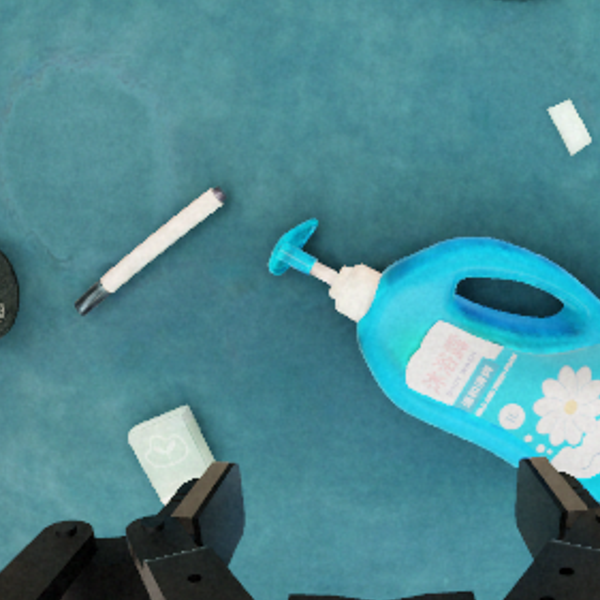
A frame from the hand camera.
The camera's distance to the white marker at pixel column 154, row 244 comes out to 38.3 cm.
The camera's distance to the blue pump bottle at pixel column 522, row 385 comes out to 32.3 cm.
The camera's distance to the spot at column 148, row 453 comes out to 40.7 cm.
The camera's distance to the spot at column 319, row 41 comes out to 36.0 cm.
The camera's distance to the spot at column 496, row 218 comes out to 36.6 cm.
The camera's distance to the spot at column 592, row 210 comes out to 35.5 cm.
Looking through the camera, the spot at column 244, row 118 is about 37.5 cm away.
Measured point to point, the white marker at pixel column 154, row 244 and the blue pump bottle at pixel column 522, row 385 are 26.9 cm apart.
